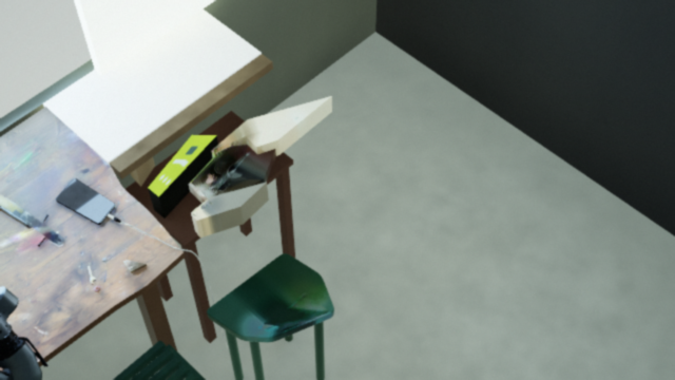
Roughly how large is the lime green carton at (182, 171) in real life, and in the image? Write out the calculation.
True size: about 26.3 cm
Edges: (153, 207), (213, 135)
Size in the image = sqrt((213 - 153)^2 + (207 - 135)^2) = 94 px
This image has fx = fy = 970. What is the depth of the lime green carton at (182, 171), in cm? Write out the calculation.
Distance = focal length * true size / size in the image = 970 * 26.3 / 94 = 271.4 cm
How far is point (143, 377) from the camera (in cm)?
258.7
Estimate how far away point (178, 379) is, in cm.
258.5
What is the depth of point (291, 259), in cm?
279.5
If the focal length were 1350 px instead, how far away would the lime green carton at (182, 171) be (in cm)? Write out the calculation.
Distance = focal length * true size / size in the image = 1350 * 26.3 / 94 = 377.7 cm
